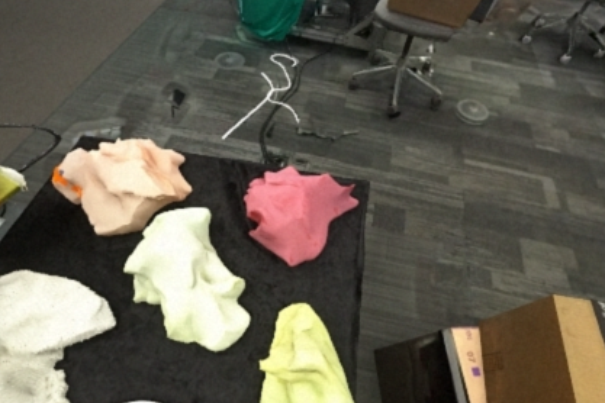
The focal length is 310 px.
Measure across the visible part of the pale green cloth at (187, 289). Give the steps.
True span ≈ 22.4 cm
Opposite edges: (153, 220), (218, 350)
Span in pixels = √((218 - 153)² + (350 - 220)²) = 145 px
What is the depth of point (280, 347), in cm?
40.1
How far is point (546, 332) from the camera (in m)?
0.605
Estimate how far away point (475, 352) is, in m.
0.785
